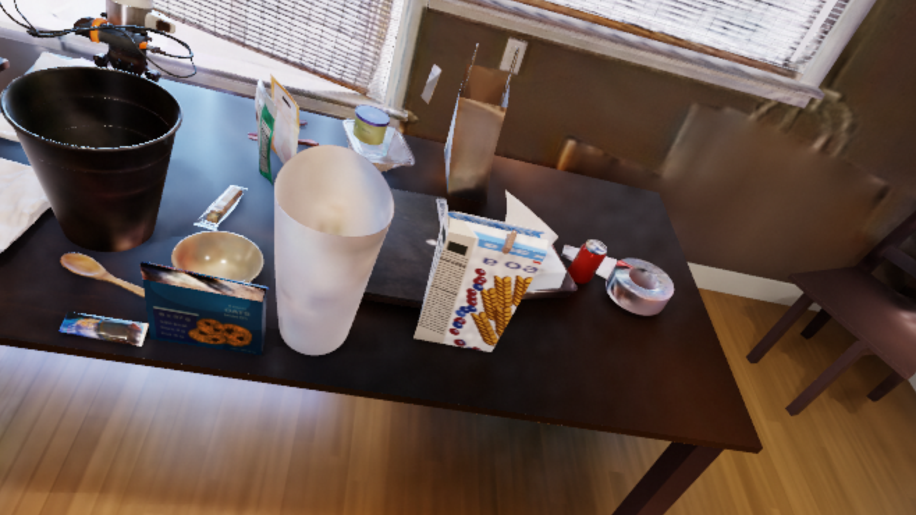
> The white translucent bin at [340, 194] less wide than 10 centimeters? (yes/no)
no
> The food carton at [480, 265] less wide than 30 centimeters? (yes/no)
yes
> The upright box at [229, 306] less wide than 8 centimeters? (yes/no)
no
